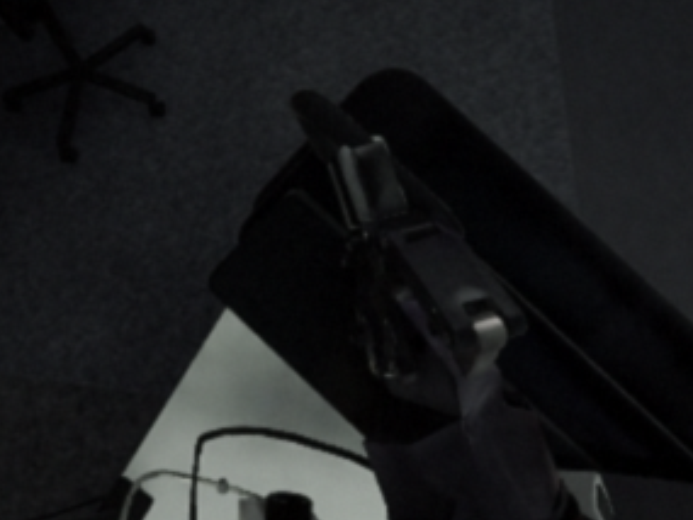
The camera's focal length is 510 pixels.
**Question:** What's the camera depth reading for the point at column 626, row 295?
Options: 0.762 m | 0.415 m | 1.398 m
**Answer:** 0.415 m

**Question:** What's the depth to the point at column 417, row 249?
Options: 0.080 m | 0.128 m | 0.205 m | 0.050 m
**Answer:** 0.205 m

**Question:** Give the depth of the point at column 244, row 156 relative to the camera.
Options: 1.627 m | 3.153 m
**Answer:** 1.627 m

